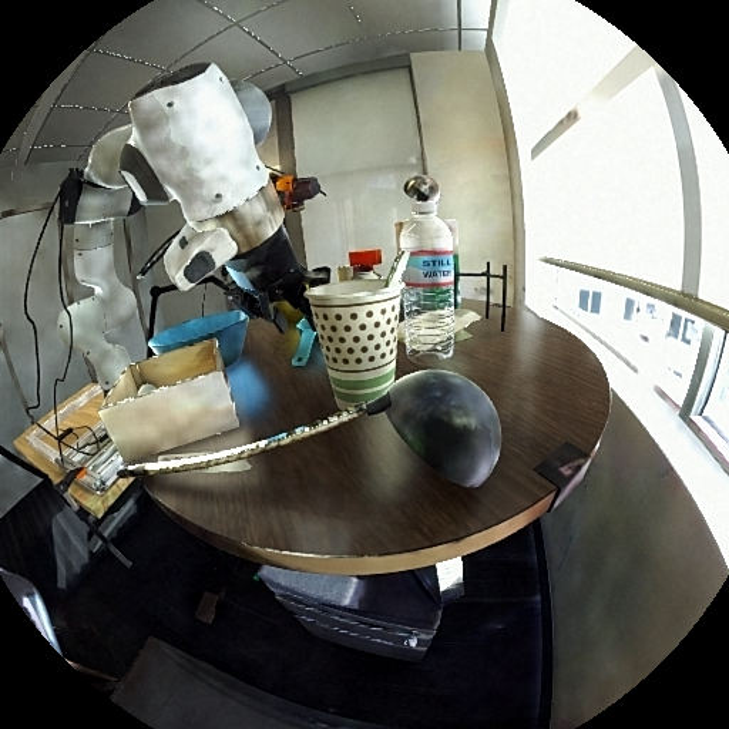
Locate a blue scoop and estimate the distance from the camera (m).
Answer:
(308,335), 0.434 m

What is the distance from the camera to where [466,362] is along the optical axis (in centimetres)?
35.4

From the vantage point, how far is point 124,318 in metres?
0.585

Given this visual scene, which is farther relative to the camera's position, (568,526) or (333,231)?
(333,231)

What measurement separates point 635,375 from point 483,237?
1409 millimetres

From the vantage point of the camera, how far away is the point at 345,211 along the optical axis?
1878mm

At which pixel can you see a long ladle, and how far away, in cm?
(436, 415), 14.6 cm

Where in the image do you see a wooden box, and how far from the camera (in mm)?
(187,392), 224 mm

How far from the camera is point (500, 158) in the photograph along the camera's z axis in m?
1.438

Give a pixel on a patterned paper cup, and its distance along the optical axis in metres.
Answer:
(369,309), 0.219 metres

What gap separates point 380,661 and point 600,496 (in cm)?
87.8

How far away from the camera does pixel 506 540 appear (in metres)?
1.015

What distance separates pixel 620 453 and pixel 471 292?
1560 millimetres

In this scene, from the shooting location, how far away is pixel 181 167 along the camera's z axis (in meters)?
0.147

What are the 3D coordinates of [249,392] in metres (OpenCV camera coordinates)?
(-0.139, 0.034, 0.331)

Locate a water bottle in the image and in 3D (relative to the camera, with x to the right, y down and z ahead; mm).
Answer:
(433, 308), at (78, -64, 318)

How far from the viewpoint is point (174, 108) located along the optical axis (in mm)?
108

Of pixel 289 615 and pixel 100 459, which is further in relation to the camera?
pixel 289 615

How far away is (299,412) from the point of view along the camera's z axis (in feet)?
0.924

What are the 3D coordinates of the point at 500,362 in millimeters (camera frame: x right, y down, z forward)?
(174, -3, 343)

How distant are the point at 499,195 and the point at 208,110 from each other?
198.3 cm

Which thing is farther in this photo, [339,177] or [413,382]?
[339,177]
